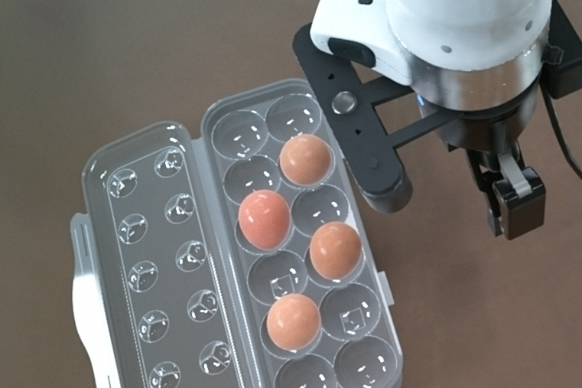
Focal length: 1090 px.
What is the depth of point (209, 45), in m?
1.00
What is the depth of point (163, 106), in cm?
97.8
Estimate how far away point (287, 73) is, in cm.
97.7
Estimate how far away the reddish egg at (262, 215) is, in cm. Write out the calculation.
Real size ≈ 4.5 cm
Opposite edges: (245, 198), (285, 238)
Size in the image = √((285 − 245)² + (238 − 198)²) = 57 px
Distance from the camera = focal length × real size / size in the image = 1090 × 4.5 / 57 = 86.1 cm
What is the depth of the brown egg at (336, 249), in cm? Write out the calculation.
Real size ≈ 4.6 cm
Opposite edges: (336, 221), (336, 279)
Size in the image = 279 − 221 = 58 px
Distance from the camera = focal length × real size / size in the image = 1090 × 4.6 / 58 = 86.4 cm
